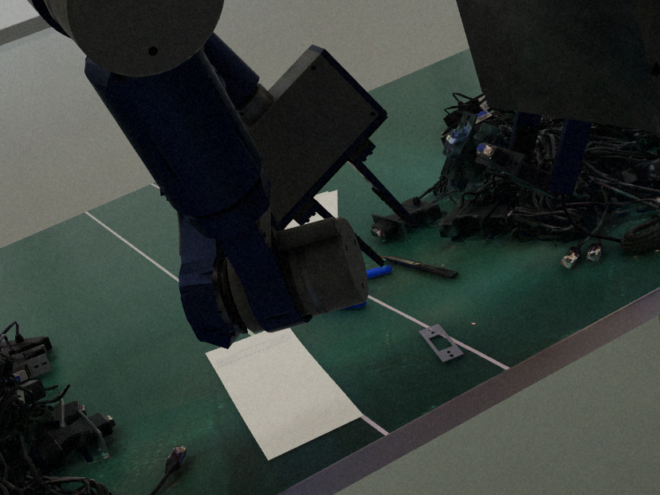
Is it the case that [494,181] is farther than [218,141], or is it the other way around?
[494,181]

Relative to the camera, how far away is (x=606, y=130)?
1.41m

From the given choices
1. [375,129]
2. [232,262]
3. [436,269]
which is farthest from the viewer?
[436,269]

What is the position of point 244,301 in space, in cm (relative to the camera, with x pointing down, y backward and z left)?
(3.7, -79.8, 5.9)

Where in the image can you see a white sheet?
(280, 387)

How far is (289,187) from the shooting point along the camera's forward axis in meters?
1.02

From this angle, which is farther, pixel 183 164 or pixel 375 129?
pixel 375 129

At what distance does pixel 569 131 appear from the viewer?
1.08 meters

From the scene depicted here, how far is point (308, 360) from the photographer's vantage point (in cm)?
118.5

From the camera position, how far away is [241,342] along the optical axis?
1286 millimetres

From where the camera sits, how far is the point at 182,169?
69.9 centimetres

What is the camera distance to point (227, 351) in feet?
4.18

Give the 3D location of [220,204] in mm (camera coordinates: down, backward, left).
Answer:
(-27, -722, 68)

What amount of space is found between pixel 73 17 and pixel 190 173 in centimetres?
21.2

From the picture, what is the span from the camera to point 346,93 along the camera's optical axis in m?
1.01

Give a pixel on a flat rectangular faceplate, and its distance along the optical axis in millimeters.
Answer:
[424,332], 1156 millimeters

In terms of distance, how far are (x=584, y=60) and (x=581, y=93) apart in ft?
0.07

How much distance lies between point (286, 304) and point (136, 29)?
1.029ft

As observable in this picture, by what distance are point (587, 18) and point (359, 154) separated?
0.43 meters
